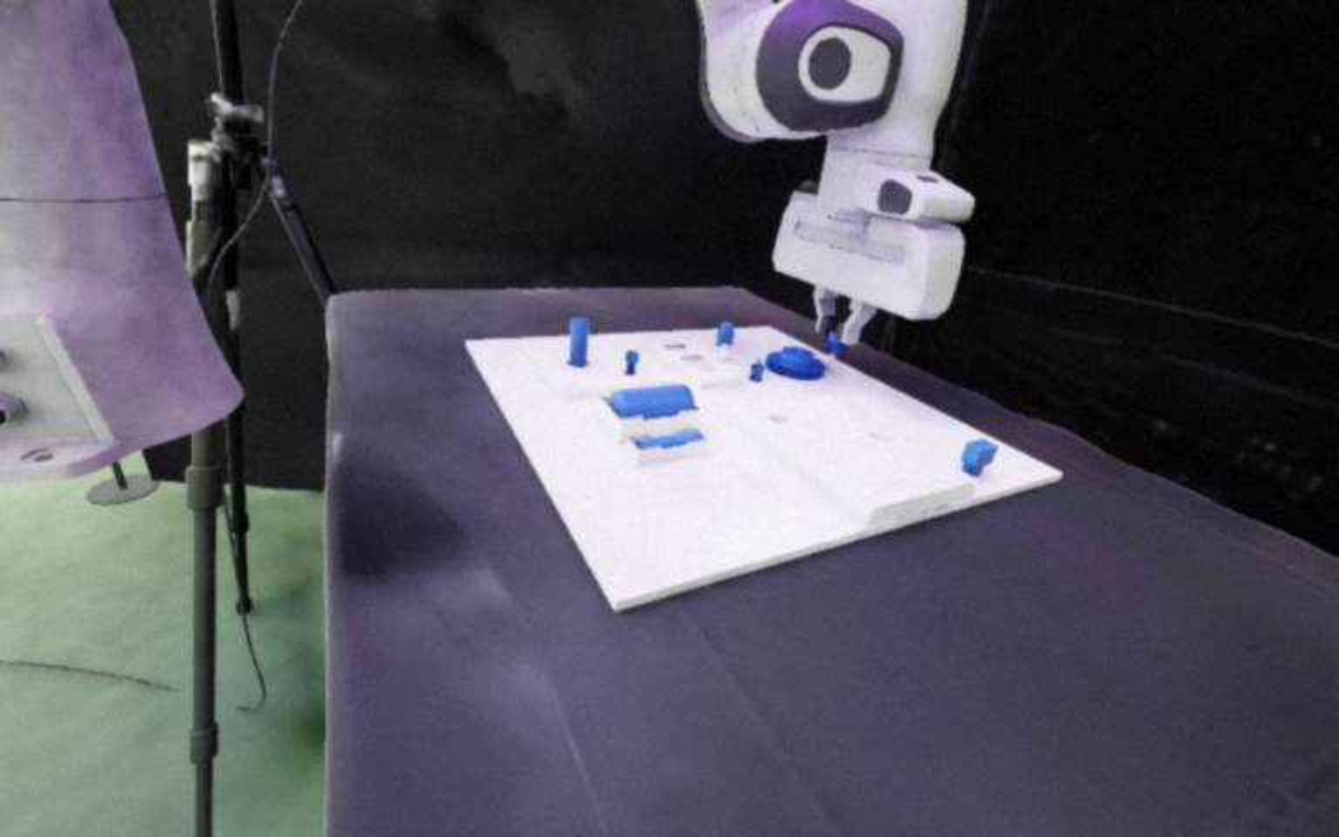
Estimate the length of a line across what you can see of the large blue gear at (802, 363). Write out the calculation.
Physical size ≈ 6.3 cm
Edge pixels: (765, 360), (826, 366)
Apparent size = √((826 − 765)² + (366 − 360)²) = 61 px
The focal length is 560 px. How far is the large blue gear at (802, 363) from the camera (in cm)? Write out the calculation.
Distance = focal length × physical size / apparent size = 560 × 6.3 / 61 = 57.8 cm
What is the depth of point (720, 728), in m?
0.220
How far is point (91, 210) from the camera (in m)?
0.304
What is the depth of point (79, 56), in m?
0.284
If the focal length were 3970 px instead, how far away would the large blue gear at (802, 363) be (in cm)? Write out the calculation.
Distance = focal length × physical size / apparent size = 3970 × 6.3 / 61 = 410.0 cm
